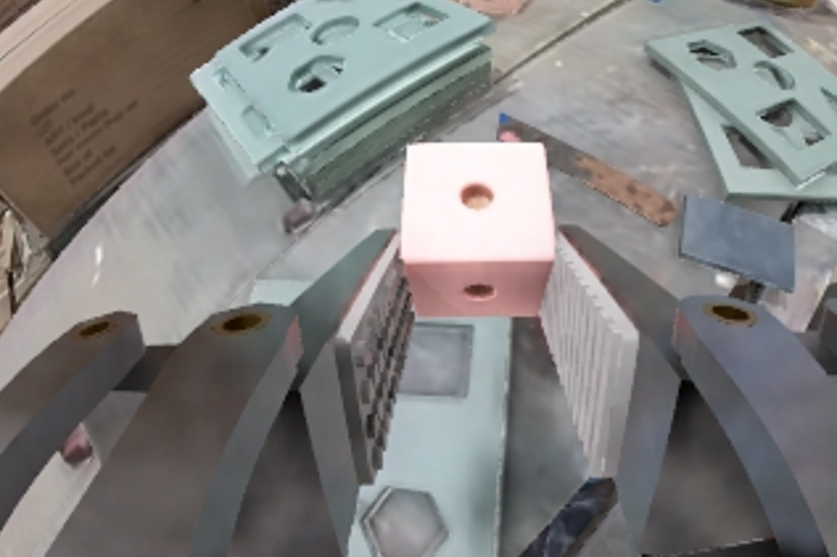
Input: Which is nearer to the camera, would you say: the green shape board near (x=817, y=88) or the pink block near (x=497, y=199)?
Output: pink block
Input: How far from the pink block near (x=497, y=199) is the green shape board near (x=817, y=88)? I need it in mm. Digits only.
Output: 285
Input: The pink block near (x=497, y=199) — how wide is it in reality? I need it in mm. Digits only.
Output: 29
